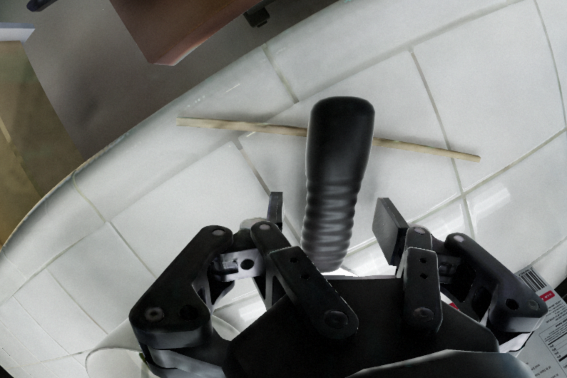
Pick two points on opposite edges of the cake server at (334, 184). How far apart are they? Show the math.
Actual size ~ 2.6 cm
Edge pixels: (306, 182), (360, 187)
Size in the image = sqrt((360 - 306)**2 + (187 - 182)**2) = 54 px
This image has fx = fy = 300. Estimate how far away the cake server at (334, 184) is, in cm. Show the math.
Depth = focal length * actual size / size in the image = 300 * 2.6 / 54 = 14.4 cm
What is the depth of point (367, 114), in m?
0.113
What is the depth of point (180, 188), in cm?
17.7
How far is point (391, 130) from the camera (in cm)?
16.2
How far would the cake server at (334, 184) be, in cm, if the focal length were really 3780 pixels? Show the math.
Depth = focal length * actual size / size in the image = 3780 * 2.6 / 54 = 182.0 cm
